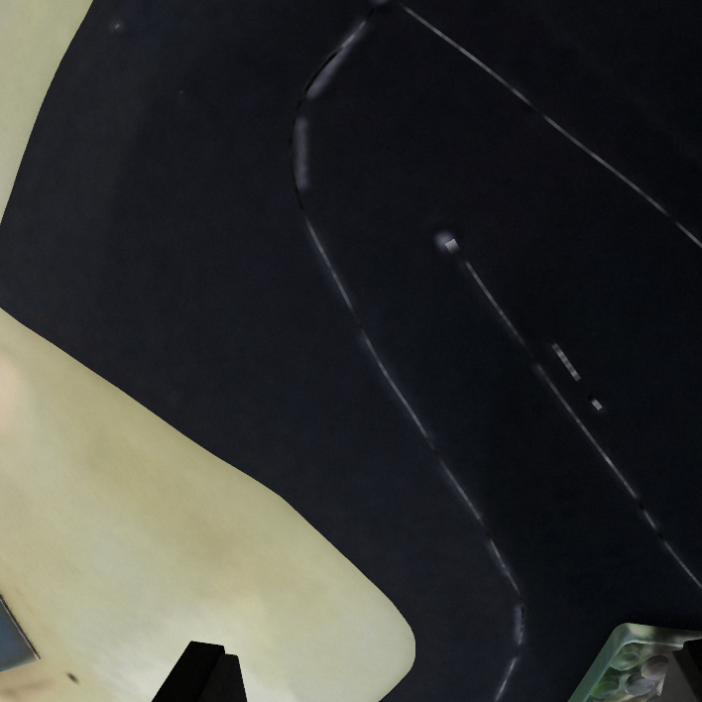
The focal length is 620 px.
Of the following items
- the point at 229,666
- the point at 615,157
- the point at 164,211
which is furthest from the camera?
the point at 164,211

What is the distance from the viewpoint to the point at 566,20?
0.520ft

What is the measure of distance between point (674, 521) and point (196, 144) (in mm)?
213

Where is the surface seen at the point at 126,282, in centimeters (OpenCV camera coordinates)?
(-7.8, -2.2, 20.4)

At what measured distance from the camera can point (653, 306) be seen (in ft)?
0.594

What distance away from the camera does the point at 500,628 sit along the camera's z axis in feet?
0.746

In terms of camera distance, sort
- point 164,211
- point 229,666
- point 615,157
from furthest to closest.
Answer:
point 164,211 → point 615,157 → point 229,666

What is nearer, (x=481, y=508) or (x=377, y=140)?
(x=377, y=140)

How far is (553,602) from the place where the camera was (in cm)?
22.1

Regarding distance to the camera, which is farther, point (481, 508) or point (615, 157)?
point (481, 508)

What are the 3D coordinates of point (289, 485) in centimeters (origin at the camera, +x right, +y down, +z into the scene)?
(-2.3, 4.8, 21.9)

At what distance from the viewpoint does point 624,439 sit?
0.196 metres

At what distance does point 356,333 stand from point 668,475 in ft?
0.397

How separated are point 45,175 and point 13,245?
0.030 meters

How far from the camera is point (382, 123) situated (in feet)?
0.580

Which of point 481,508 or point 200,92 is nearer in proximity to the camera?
point 200,92

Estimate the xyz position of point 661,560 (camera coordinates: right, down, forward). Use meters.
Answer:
(0.116, 0.084, 0.209)

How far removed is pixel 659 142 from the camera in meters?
0.165

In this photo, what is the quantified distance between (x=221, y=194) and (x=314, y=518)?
117 millimetres

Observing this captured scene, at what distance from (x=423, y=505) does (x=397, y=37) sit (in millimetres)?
155

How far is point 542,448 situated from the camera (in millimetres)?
201

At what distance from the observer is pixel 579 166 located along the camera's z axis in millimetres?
172

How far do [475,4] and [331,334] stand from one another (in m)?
0.112
